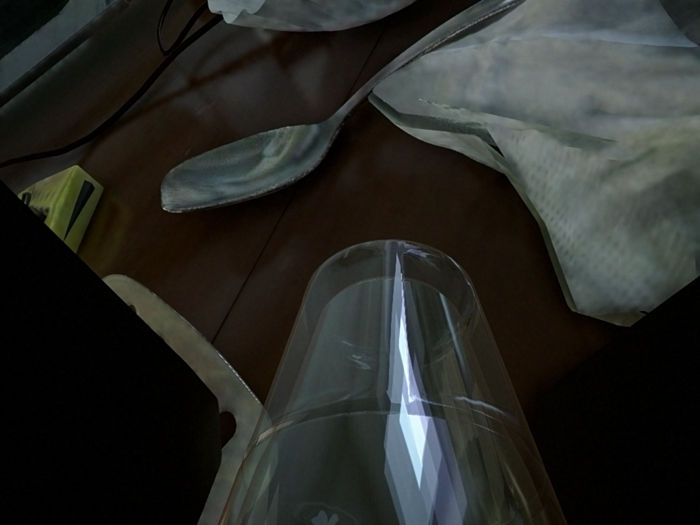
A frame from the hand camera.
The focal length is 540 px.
Q1. pointing at the surface at [176, 24]: required horizontal and vertical move
Round it.
A1. Left 5 inches; up 5 inches

Q2. Report the surface at [569, 230]'s offset above or below the gripper's aim line in the gripper's frame. Round it.
A2. Up 1 inch

Q3. How far are you from the surface at [168, 18]? Measure from the fingertips. Round it.
A3. 15 inches

